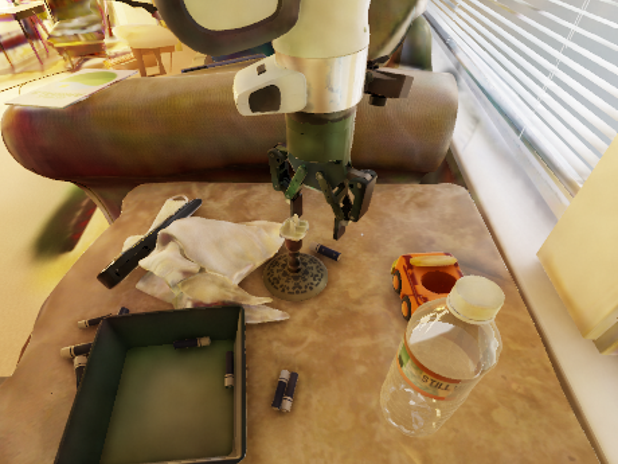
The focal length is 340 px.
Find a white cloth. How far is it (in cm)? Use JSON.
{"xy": [231, 241], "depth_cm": 47.7}
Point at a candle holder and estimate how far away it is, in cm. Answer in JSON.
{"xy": [280, 277], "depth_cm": 47.5}
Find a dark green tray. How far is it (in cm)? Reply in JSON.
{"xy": [173, 420], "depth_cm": 36.0}
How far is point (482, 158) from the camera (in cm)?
76.3
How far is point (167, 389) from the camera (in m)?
0.384
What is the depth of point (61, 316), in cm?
47.1
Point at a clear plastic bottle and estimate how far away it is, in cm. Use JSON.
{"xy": [413, 397], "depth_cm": 27.9}
